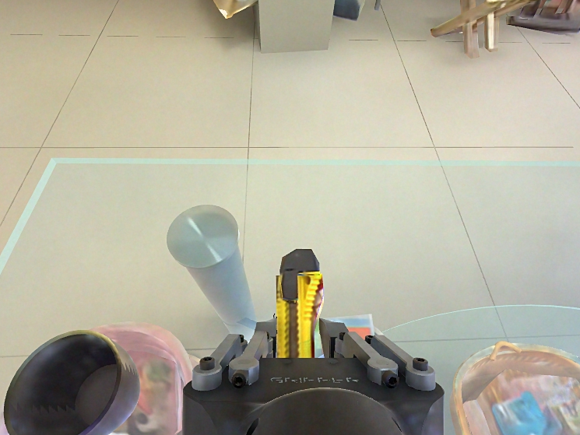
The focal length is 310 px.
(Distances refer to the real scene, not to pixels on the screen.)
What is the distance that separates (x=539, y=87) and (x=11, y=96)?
6.138ft

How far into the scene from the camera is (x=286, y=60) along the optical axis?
1.183 m

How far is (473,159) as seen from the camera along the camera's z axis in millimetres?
943

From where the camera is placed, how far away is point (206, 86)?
1.083 meters

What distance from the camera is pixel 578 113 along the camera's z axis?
3.531 feet

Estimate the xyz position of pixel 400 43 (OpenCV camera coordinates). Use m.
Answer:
(0.463, -0.729, 1.275)

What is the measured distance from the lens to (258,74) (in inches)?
44.51

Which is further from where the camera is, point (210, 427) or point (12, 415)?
point (12, 415)

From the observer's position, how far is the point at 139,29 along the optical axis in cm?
126.1

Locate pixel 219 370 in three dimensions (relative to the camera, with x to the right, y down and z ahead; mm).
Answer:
(-25, 54, 107)

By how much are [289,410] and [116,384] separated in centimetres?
14.8

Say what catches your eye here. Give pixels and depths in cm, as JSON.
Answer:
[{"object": "dark cup", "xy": [46, 395], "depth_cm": 19.6}]

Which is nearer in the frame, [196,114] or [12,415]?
[12,415]

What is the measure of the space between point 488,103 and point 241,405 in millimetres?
1314

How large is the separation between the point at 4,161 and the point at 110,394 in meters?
0.993

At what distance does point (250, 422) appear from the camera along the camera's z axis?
86 mm

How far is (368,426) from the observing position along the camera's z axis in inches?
2.71

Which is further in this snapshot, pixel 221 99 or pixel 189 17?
pixel 189 17
